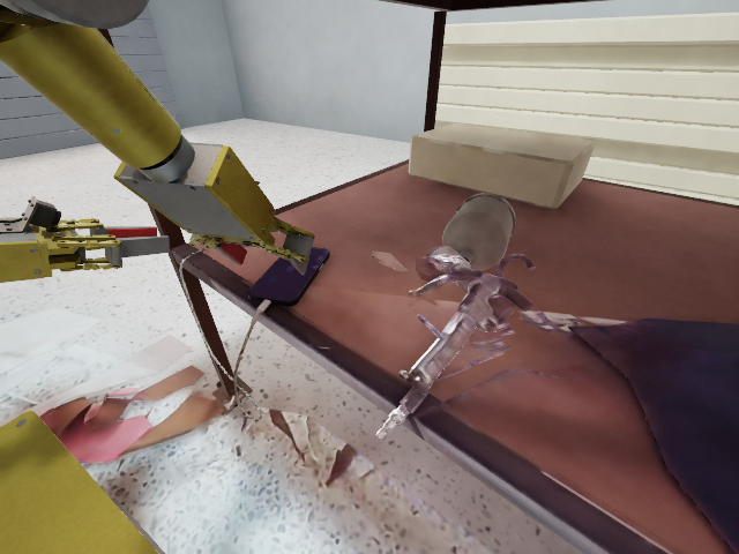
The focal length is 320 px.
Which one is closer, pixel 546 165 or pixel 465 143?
pixel 546 165

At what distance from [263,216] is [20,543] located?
0.502 meters

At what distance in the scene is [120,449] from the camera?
30.06 inches

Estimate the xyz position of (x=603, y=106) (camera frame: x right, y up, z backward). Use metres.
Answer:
(1.181, 0.860, -1.641)

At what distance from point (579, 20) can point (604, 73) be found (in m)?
0.276

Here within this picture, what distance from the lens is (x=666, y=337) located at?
14.94 inches

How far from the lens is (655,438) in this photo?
0.934ft

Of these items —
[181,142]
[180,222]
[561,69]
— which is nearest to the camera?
[181,142]

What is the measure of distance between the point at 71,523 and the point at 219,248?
1.295 ft

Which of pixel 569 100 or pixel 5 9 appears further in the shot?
pixel 569 100

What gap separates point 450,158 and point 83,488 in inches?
35.40

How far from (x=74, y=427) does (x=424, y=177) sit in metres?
1.079

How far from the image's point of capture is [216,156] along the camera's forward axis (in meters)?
0.254

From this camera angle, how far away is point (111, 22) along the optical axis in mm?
120

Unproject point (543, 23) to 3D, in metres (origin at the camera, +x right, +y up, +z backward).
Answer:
(0.858, 1.251, -1.604)

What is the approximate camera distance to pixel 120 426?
31.99 inches

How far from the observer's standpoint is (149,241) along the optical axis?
0.425 m

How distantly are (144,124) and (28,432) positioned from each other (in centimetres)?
59.6

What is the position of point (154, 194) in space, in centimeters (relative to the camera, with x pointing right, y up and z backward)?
(-18.2, 7.0, -27.5)

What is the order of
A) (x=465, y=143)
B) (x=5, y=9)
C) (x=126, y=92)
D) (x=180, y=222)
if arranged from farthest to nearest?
1. (x=465, y=143)
2. (x=180, y=222)
3. (x=126, y=92)
4. (x=5, y=9)

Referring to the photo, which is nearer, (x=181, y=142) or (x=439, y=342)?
(x=181, y=142)

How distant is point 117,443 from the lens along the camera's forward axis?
0.775 metres

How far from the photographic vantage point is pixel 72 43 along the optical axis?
6.47 inches
